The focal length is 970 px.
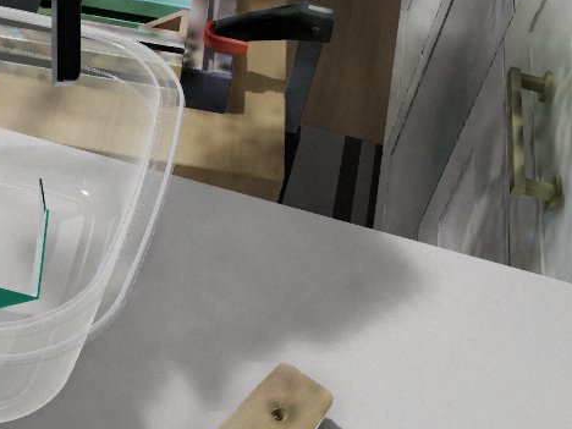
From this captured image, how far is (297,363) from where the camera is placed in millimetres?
351

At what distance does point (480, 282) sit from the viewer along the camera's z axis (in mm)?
400

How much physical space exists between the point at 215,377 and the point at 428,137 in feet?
3.279

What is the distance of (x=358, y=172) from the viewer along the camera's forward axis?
6.063 feet

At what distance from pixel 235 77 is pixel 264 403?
0.487 meters

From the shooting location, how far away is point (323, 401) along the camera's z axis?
0.321 m

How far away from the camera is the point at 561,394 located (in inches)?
14.54

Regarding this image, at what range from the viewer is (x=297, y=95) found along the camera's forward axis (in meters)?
0.764

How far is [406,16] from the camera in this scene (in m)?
1.918

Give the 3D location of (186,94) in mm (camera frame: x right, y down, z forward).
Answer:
(-75, -90, 725)

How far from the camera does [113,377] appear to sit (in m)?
0.329

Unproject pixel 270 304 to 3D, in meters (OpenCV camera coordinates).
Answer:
(-0.006, 0.034, 0.367)

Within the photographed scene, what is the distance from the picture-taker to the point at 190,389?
13.09 inches

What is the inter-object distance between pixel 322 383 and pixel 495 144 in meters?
0.600

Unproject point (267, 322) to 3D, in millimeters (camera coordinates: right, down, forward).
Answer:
(-7, 39, 361)
